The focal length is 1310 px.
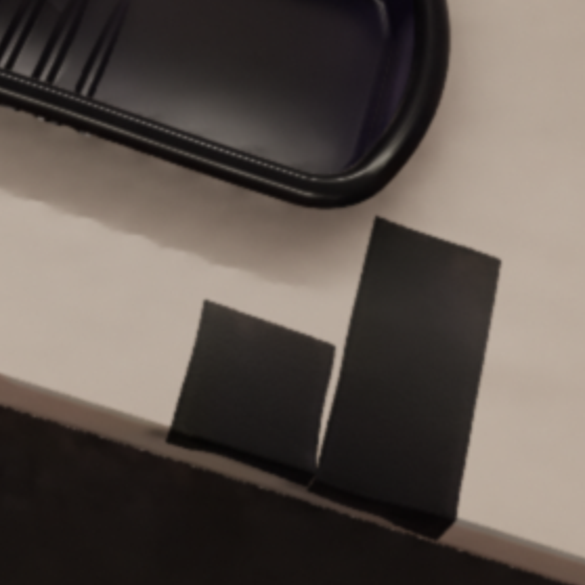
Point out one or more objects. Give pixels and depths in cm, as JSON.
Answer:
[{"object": "black baking tray", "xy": [189, 53], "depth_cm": 51.7}]

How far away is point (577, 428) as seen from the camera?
47.8cm

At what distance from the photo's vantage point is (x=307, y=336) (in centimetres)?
47.1

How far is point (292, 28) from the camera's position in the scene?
21.05 inches

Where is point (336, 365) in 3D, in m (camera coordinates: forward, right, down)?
(0.468, 0.015, 0.025)

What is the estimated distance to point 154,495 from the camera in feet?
4.029

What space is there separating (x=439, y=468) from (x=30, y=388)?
0.141 metres

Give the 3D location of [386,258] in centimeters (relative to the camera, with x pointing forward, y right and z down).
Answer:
(49.4, 3.5, -1.3)

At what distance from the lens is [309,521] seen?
125.3 cm

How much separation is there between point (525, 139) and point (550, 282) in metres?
0.065

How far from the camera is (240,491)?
125.0 centimetres

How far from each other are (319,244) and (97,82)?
10.7cm

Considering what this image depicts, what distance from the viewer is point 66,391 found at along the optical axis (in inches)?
17.34

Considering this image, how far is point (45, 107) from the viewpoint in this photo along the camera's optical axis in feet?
1.496
